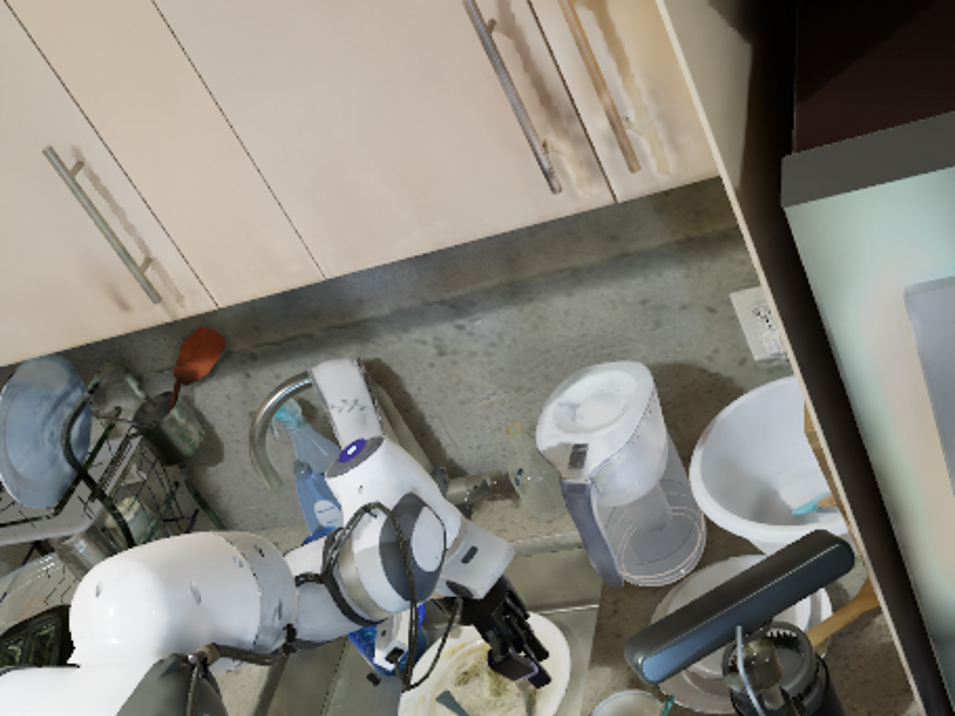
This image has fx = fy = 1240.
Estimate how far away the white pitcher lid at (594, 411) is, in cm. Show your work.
Physical span ≈ 17.6 cm
Edges: (544, 457), (645, 366)
Span in the image = √((645 - 544)² + (457 - 366)²) = 136 px
Depth = focal length · physical span / span in the image = 1240 · 17.6 / 136 = 160.5 cm
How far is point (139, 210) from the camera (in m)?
1.331
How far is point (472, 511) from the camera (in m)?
1.896
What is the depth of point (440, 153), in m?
1.216
